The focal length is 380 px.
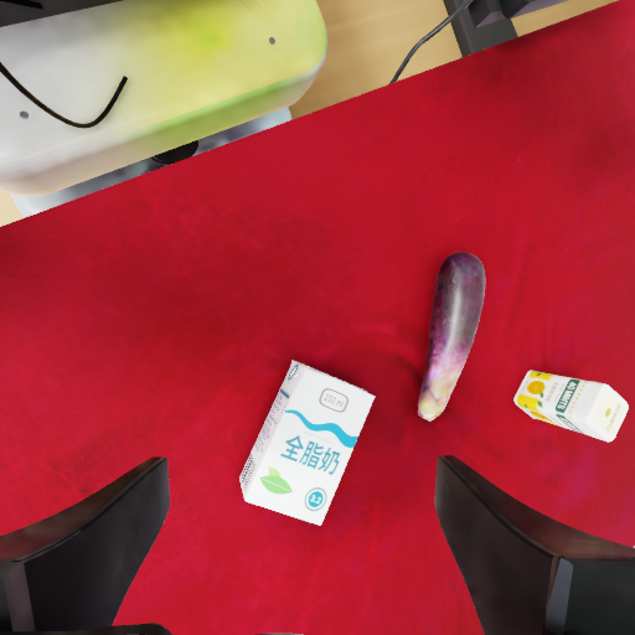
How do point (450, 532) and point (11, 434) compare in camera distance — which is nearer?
point (450, 532)

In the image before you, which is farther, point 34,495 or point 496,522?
point 34,495

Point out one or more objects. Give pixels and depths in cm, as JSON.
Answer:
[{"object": "eggplant", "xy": [457, 328], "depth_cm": 33.7}]

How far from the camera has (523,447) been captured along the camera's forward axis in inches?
16.41

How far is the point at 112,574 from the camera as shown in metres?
0.108

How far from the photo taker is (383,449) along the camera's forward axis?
1.179 ft

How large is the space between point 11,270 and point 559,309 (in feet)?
1.662

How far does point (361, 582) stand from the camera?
1.166 ft

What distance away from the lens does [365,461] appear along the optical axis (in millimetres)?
353

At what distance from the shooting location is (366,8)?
1.154 meters

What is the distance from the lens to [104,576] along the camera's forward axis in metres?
0.104

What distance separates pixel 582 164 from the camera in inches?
17.09

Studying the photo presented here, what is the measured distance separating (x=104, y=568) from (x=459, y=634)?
1.439ft

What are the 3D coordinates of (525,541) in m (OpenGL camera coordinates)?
(0.046, -0.050, -0.086)

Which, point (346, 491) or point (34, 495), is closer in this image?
point (34, 495)

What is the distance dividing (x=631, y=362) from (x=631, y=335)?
0.034 metres

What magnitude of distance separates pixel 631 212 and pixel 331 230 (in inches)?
15.42

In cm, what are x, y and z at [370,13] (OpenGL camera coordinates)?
(15.9, 91.8, -115.9)
